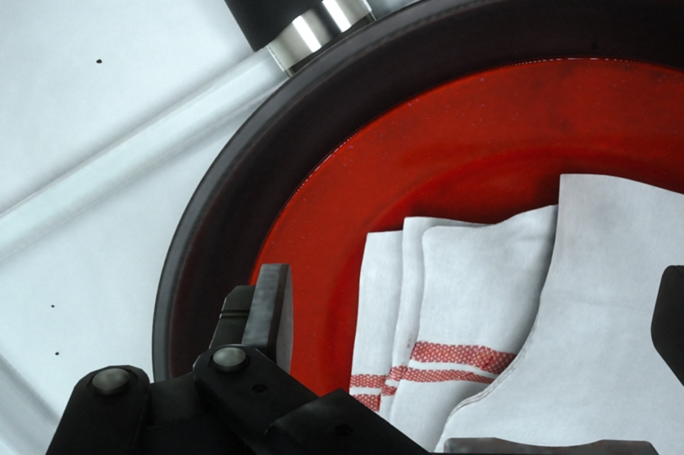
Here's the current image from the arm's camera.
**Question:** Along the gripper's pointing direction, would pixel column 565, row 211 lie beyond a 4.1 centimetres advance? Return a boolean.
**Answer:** True

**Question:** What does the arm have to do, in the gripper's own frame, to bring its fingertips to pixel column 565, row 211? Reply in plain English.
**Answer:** In the end effector's frame, the offset from the fingertips to pixel column 565, row 211 is 5.4 centimetres to the right, 1.5 centimetres down and 8.6 centimetres forward.

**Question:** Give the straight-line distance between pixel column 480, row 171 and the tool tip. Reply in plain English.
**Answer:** My estimate: 11.4 centimetres.

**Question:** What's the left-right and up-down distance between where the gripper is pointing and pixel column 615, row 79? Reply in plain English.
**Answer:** Move the gripper 6.7 centimetres to the right and 3.3 centimetres up.

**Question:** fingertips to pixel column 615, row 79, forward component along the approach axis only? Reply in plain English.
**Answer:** Approximately 9.3 centimetres.

